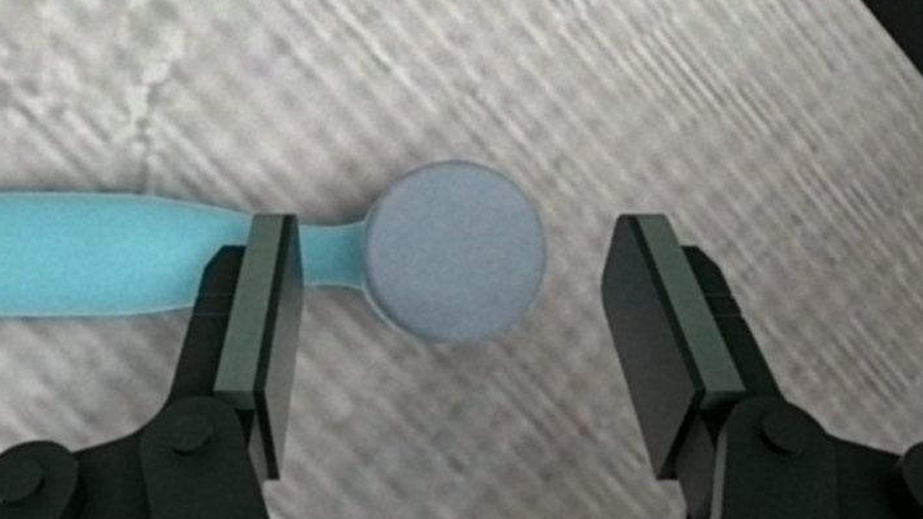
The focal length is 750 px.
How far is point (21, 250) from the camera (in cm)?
14.8
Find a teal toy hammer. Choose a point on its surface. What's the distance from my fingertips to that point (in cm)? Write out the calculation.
Where the fingertips would meet: pixel (456, 262), depth ≈ 13.0 cm
Teal toy hammer: pixel (22, 269), depth ≈ 14.8 cm
Forward = object depth − fingertip depth = 14.8 − 13.0 = 1.8 cm
Right of the fingertips ≈ -8.4 cm
Down from the fingertips ≈ 0.3 cm
Distance = √(forward² + right² + down²) = √(1.8² + (-8.4)² + 0.3²) = 8.6 cm
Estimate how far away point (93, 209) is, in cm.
15.3
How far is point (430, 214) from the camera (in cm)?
12.5
